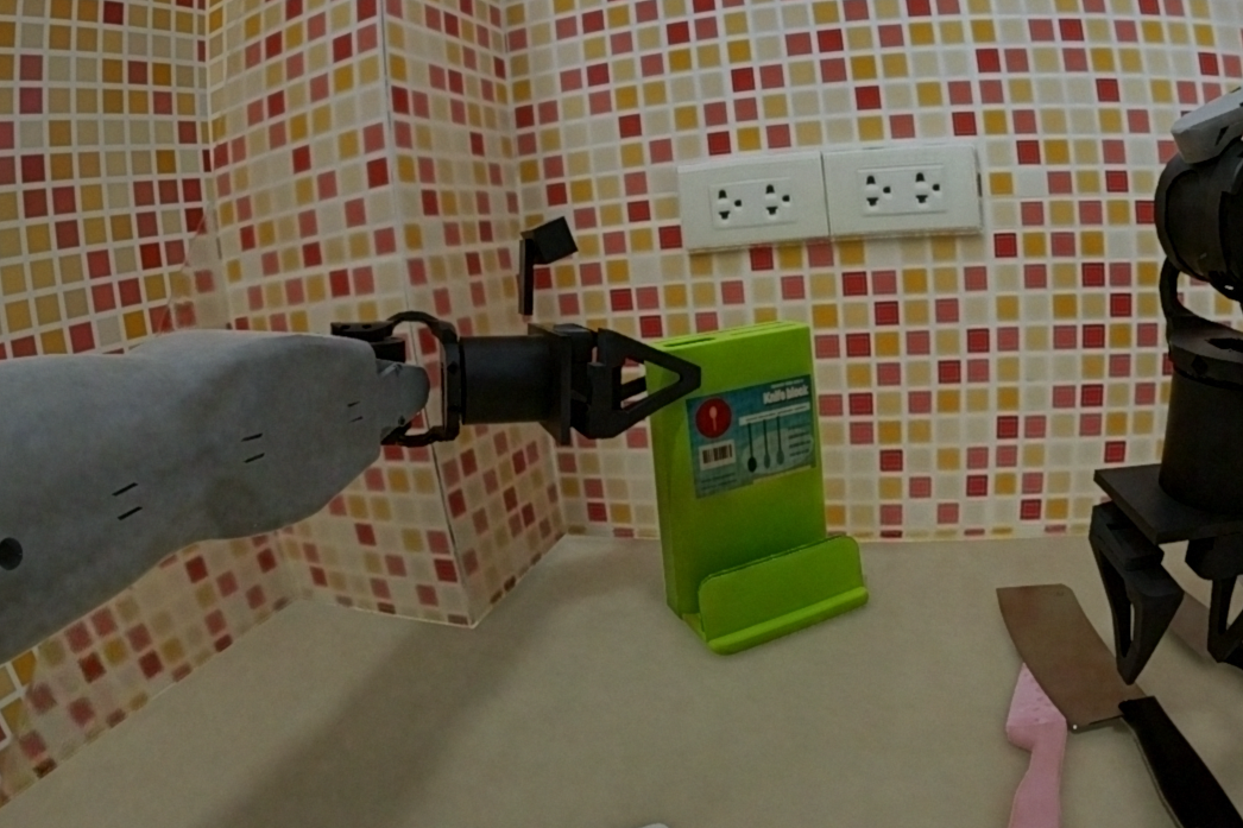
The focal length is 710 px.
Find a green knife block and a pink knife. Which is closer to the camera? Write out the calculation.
Green knife block: at (732, 468), depth ≈ 49.5 cm
Pink knife: at (1029, 806), depth ≈ 26.1 cm
Compare the depths: 26.1 < 49.5
Closer: pink knife
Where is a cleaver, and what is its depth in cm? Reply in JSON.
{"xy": [1083, 677], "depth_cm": 35.6}
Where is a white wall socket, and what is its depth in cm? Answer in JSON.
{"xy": [912, 194], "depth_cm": 51.6}
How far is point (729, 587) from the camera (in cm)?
47.2
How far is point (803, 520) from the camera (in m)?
0.53
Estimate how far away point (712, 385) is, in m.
0.48
